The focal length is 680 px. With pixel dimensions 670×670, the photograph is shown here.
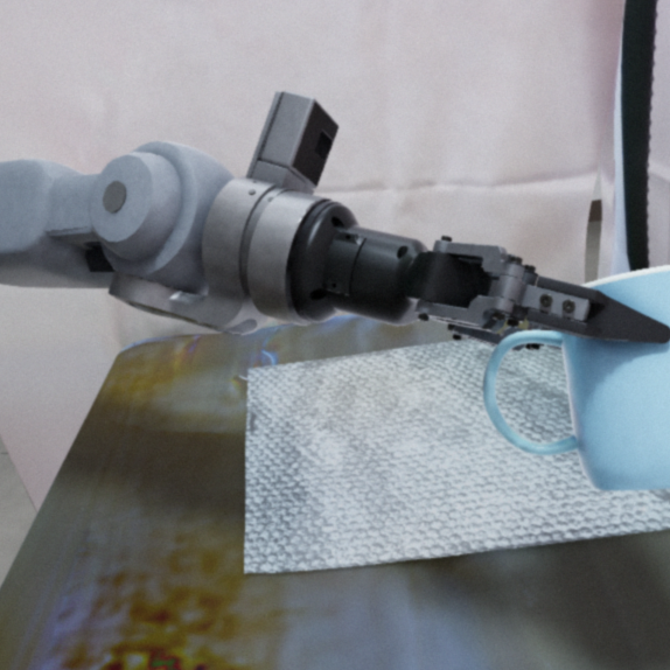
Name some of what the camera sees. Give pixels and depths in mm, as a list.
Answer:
- light blue mug (614, 390): 301 mm

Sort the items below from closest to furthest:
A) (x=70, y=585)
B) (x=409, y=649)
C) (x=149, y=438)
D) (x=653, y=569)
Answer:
(x=409, y=649), (x=653, y=569), (x=70, y=585), (x=149, y=438)

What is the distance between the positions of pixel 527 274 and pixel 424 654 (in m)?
0.24

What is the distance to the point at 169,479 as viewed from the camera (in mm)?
581

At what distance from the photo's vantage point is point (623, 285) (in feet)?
0.99

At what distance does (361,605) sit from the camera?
435 mm

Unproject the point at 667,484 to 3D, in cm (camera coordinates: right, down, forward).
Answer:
(14.6, 6.6, 28.9)

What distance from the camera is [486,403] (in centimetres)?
34.7

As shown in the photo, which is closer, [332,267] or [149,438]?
[332,267]

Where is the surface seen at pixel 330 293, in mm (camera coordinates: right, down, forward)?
(-2, -22, 381)

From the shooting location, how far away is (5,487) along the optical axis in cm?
182.8

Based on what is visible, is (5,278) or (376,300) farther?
(5,278)

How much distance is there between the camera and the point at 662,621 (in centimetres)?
39.6

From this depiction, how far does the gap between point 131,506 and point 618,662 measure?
1.258 feet

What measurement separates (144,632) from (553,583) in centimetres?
27.5

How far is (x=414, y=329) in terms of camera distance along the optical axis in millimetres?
768

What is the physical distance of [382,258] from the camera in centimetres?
36.5

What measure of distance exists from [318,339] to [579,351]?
1.566 ft
